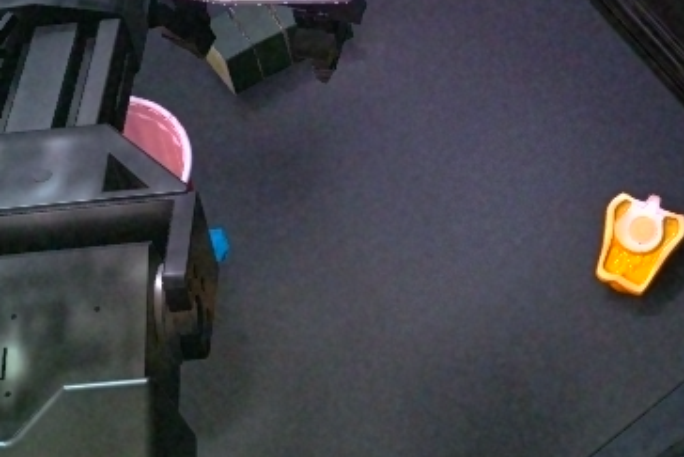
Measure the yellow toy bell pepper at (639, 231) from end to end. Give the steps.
True span ≈ 5.9 cm
Edges: (602, 281), (661, 203)
Span in the image = √((661 - 602)² + (281 - 203)²) = 98 px
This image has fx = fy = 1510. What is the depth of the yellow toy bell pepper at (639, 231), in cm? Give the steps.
Distance = focal length × true span / span in the image = 1510 × 5.9 / 98 = 90.9 cm
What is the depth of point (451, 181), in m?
0.949
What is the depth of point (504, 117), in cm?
97.4
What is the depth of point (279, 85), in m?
0.998
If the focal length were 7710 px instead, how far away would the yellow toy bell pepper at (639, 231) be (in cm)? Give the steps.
Distance = focal length × true span / span in the image = 7710 × 5.9 / 98 = 464.2 cm
